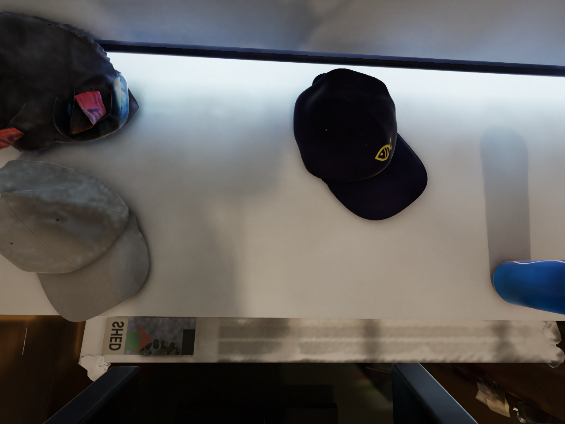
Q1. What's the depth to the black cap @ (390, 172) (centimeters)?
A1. The camera is 40.5 cm from the black cap @ (390, 172).

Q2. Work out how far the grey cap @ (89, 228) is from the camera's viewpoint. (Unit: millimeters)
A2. I'd estimate 331 mm.

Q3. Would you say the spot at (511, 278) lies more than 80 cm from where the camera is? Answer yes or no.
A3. No.

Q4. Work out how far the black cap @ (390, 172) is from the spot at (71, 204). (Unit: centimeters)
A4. The distance is about 46.2 cm.

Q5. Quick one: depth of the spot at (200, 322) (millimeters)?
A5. It's 511 mm away.

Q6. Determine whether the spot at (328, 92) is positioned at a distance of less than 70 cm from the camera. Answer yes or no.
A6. Yes.

